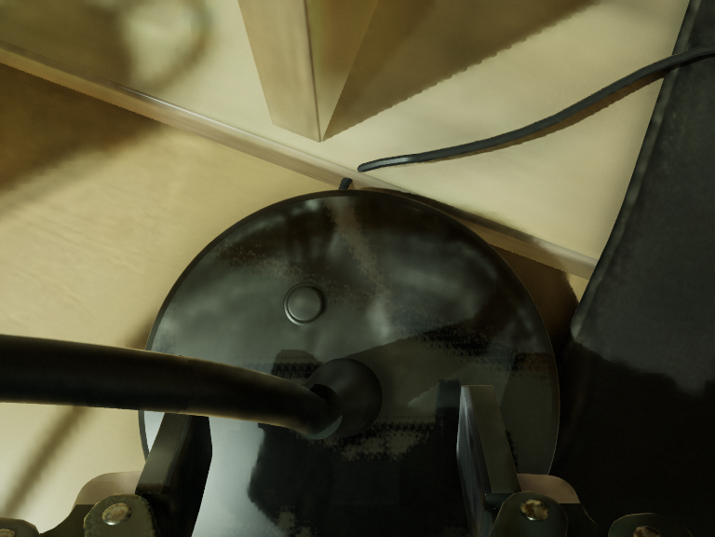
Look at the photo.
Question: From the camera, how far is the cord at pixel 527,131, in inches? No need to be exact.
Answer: Approx. 8 inches.

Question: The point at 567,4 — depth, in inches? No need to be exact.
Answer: Approx. 9 inches.

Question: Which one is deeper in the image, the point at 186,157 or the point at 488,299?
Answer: The point at 186,157.

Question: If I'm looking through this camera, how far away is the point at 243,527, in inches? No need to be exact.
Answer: Approx. 8 inches.

